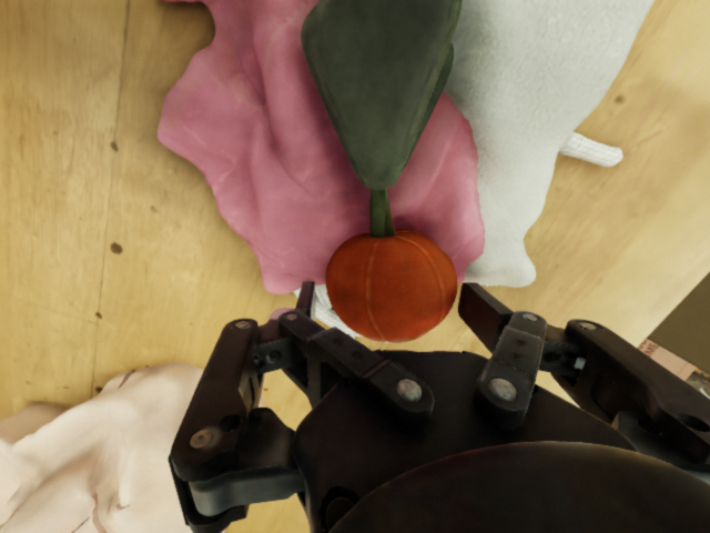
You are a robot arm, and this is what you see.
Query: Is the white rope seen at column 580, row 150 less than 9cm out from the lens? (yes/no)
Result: no
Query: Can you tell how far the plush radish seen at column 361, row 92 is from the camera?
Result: The camera is 12.2cm from the plush radish seen at column 361, row 92.
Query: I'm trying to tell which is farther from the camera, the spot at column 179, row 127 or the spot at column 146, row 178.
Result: The spot at column 146, row 178 is more distant.
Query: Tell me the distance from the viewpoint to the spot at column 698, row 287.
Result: Roughly 54.7cm from the viewpoint.
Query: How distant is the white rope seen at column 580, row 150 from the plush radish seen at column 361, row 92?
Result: Around 15.4cm.
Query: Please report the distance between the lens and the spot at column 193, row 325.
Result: About 22.8cm.
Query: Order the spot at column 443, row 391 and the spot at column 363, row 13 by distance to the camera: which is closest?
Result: Going with the spot at column 443, row 391.
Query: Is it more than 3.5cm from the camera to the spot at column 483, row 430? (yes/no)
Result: yes
